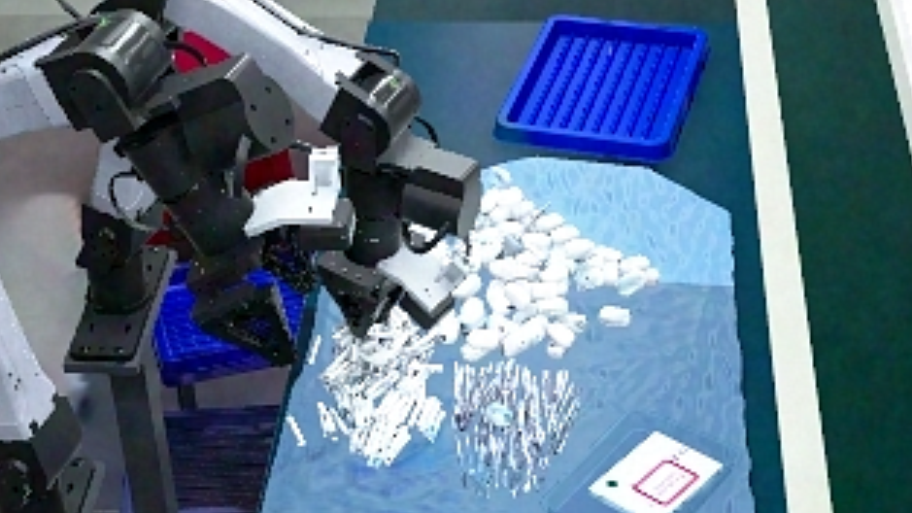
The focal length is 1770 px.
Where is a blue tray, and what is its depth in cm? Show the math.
Location: (654, 74)
Opposite edges: (519, 77), (692, 97)
Size in pixels = √((692 - 519)² + (97 - 77)²) = 174 px
Physical size ≈ 21.6 cm
Distance from the camera = focal length × physical size / size in pixels = 1770 × 21.6 / 174 = 219.7 cm
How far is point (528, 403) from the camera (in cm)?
174.8
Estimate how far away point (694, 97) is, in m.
2.201
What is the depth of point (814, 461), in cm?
166.9
